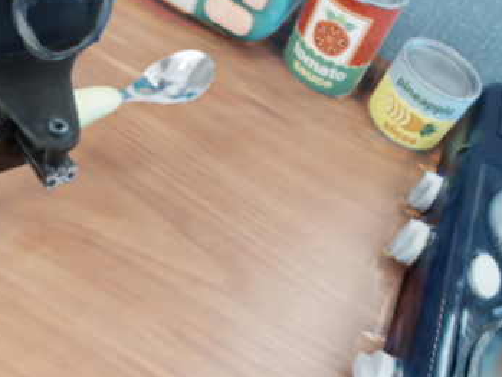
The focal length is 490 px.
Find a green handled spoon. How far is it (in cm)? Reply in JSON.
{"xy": [193, 76], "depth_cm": 26.6}
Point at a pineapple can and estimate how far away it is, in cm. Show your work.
Location: (436, 78)
Edges: (384, 135), (456, 52)
Span in the image = √((456 − 384)² + (135 − 52)²) = 110 px
Physical span ≈ 8.6 cm
Distance from the camera = focal length × physical span ÷ span in the image = 490 × 8.6 ÷ 110 = 38.3 cm
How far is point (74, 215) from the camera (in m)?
0.25
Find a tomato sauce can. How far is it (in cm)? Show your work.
Location: (338, 30)
Edges: (303, 7), (377, 51)
Span in the image = √((377 − 303)² + (51 − 7)²) = 86 px
Physical span ≈ 6.3 cm
Distance from the camera = focal length × physical span ÷ span in the image = 490 × 6.3 ÷ 86 = 35.9 cm
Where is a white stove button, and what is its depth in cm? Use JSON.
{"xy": [484, 282], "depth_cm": 26.1}
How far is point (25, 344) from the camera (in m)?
0.21
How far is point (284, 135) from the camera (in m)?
0.34
